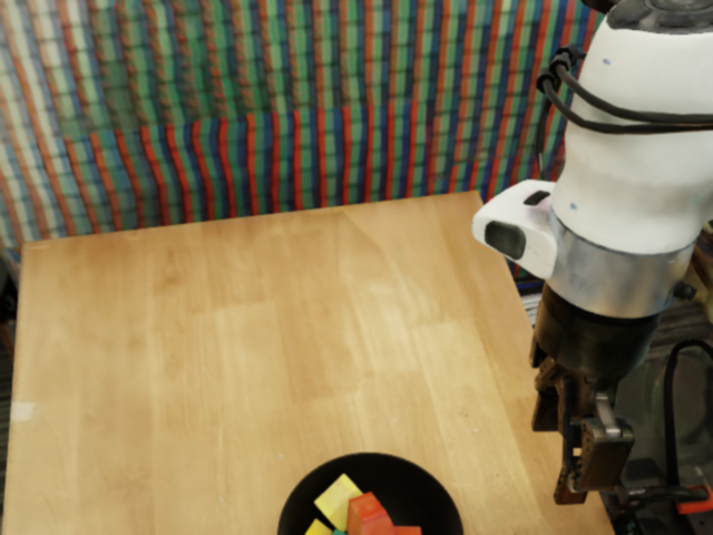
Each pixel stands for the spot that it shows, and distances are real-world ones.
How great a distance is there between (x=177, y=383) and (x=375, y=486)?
26.2 centimetres

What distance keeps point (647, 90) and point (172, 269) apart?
77.8 centimetres

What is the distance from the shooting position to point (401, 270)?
1.14 metres

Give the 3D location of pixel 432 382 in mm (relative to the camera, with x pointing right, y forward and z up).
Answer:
(87, 1022, -131)

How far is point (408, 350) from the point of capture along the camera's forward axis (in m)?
1.05

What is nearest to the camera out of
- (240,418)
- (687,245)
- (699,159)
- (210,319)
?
(699,159)

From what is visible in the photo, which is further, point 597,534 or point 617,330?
point 597,534

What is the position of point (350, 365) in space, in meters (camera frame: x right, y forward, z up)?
(-0.007, 1.036, -0.112)

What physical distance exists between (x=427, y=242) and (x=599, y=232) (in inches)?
26.10

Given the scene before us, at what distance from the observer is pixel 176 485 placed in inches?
36.61

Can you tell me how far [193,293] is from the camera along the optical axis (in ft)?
3.62

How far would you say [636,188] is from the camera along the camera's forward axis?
19.01 inches

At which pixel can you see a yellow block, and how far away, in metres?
(333, 498), 0.864 metres

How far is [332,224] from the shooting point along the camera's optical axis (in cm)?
118.6

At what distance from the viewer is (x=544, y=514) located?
0.92m

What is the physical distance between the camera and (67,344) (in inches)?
41.20

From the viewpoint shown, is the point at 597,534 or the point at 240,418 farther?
the point at 240,418

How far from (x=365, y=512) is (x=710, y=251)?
1.325 feet
